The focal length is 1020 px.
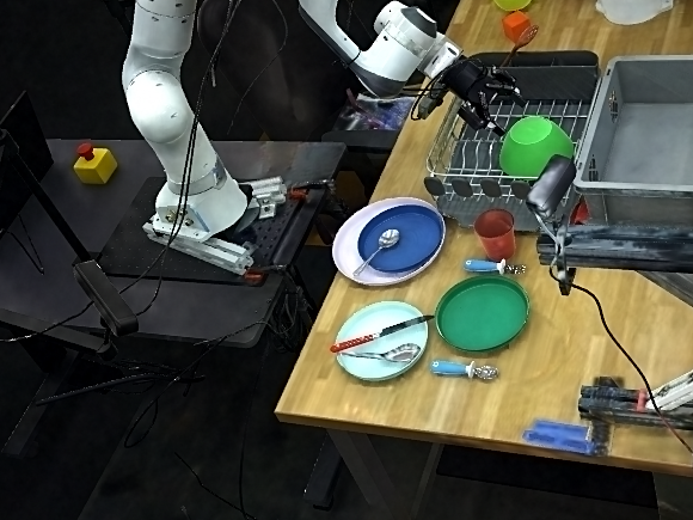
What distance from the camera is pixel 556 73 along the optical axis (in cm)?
215.7

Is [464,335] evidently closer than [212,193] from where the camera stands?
Yes

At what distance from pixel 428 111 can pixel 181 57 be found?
1.680 ft

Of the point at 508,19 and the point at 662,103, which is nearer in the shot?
the point at 662,103

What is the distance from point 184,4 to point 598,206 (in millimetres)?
877

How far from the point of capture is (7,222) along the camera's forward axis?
2592 millimetres

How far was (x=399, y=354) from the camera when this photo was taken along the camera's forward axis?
6.376 ft

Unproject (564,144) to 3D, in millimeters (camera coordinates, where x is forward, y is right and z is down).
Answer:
(2080, 448, -238)

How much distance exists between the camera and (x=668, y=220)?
6.396ft

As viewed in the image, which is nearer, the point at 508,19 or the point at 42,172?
the point at 508,19

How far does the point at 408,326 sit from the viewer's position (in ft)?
6.43

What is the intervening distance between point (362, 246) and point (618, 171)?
55.7 cm

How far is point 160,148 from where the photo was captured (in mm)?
2064

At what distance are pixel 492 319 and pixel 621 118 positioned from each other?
594mm

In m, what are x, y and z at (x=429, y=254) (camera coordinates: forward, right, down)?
(2.071, 0.169, -0.012)

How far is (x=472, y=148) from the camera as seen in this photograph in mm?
2238

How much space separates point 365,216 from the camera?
7.326 feet
